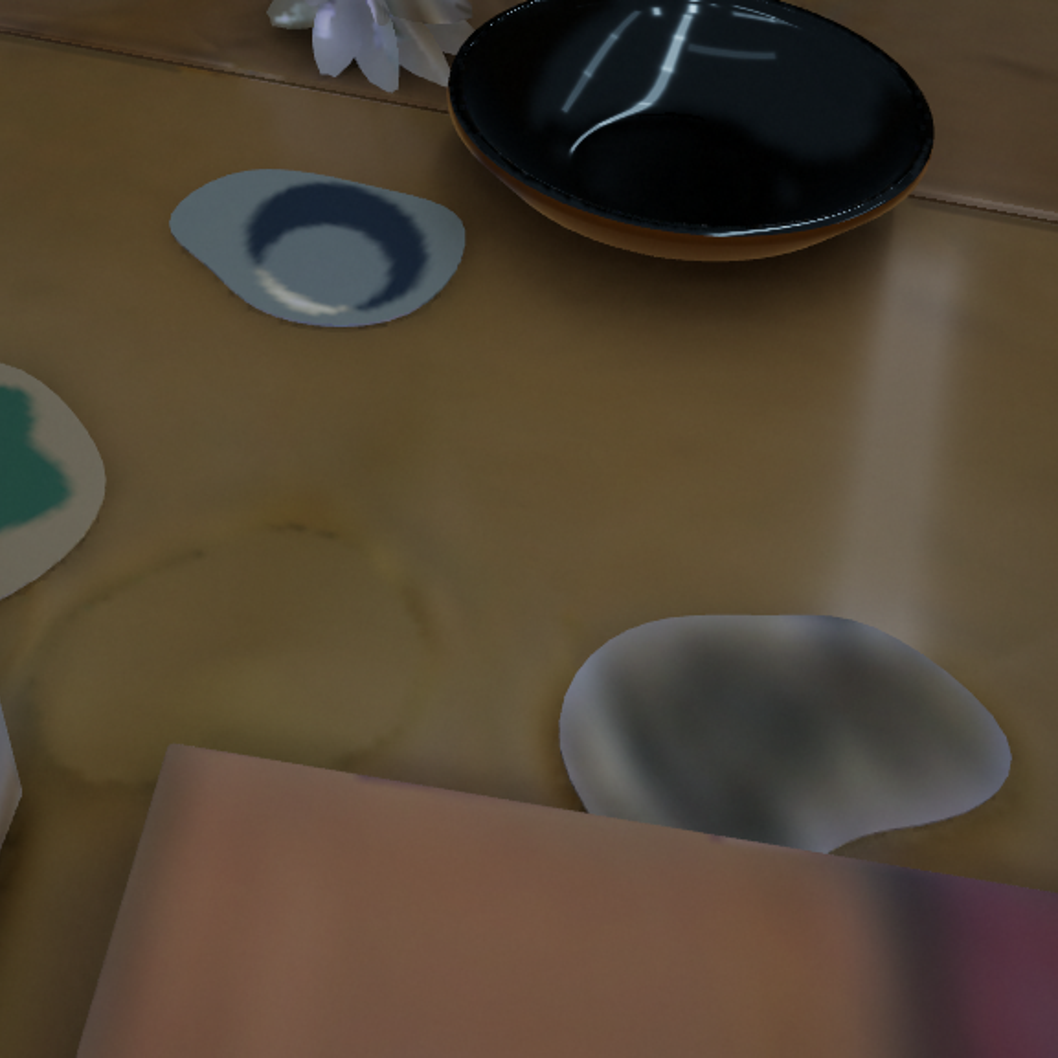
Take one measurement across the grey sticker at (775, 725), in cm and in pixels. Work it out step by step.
Physical size ~ 6.8 cm
Opposite edges: (567, 691), (1010, 765)
Size in the image = sqrt((1010 - 567)**2 + (765 - 691)**2) = 449 px
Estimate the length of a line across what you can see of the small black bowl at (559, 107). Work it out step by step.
Physical size ~ 9.8 cm
Opposite edges: (455, 130), (934, 130)
Size in the image = 934 - 455 = 479 px
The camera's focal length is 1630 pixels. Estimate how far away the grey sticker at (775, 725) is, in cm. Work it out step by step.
Depth = focal length * physical size / size in the image = 1630 * 6.8 / 449 = 24.7 cm
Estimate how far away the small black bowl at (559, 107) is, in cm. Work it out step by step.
Depth = focal length * physical size / size in the image = 1630 * 9.8 / 479 = 33.3 cm
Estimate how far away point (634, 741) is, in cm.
25.0
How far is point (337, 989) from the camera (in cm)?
19.7
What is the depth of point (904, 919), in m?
0.206
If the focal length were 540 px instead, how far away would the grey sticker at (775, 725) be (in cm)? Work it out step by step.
Depth = focal length * physical size / size in the image = 540 * 6.8 / 449 = 8.2 cm
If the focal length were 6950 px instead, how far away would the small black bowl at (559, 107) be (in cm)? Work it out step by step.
Depth = focal length * physical size / size in the image = 6950 * 9.8 / 479 = 142.2 cm
